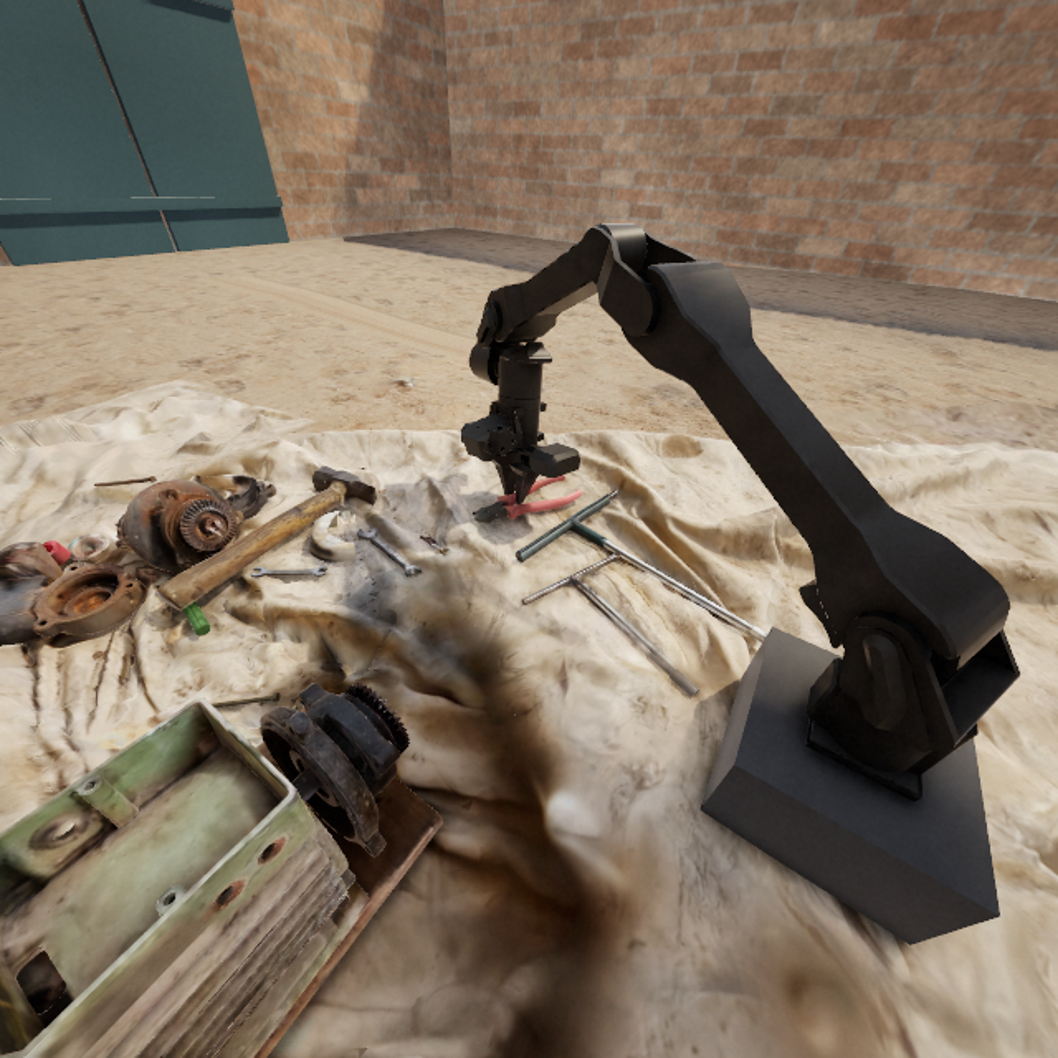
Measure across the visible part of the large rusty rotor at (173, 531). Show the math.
True size ≈ 11.4 cm
Endpoints: (147, 563), (211, 487)
Apparent size = √((211 - 147)² + (563 - 487)²) = 99 px
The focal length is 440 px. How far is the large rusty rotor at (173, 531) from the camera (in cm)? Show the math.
Distance = focal length · true size / apparent size = 440 · 11.4 / 99 = 50.7 cm
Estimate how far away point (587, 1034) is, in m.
0.26
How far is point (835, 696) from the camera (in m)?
0.29
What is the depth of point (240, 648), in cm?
46.4
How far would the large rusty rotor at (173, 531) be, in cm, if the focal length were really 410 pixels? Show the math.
Distance = focal length · true size / apparent size = 410 · 11.4 / 99 = 47.2 cm
